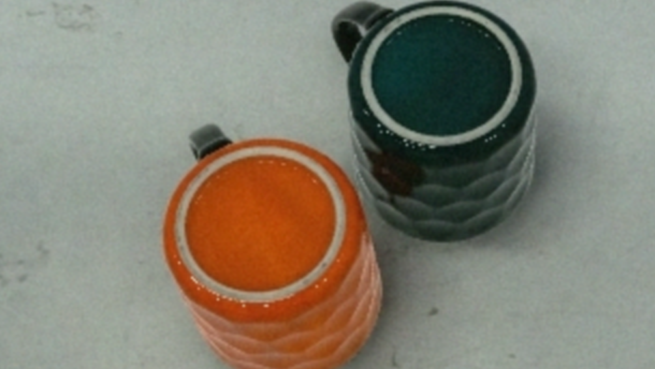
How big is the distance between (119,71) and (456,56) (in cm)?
19.8

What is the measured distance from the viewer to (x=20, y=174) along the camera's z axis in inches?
24.06

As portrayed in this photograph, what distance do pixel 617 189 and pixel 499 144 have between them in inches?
4.09

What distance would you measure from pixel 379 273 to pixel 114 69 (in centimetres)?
18.2

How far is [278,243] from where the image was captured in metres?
0.49

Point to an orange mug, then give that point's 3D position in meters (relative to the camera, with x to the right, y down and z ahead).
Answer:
(269,215), at (-0.024, 0.013, 0.495)

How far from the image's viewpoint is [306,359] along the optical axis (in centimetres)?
52.2

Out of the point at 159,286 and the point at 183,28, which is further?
the point at 183,28

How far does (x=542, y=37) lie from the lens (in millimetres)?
616

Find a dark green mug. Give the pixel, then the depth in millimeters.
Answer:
(456, 93), 511 millimeters

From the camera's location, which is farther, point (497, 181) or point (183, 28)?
point (183, 28)

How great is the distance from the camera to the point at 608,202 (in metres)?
0.57

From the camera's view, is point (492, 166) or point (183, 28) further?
point (183, 28)

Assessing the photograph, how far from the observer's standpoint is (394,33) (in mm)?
525

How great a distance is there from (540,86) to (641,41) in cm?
6.0

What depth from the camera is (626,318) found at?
546 millimetres

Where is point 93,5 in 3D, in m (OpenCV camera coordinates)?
(-0.123, -0.094, 0.651)

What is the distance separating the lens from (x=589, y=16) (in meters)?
0.62

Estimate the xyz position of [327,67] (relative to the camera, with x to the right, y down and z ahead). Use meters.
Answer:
(0.000, -0.061, 0.621)
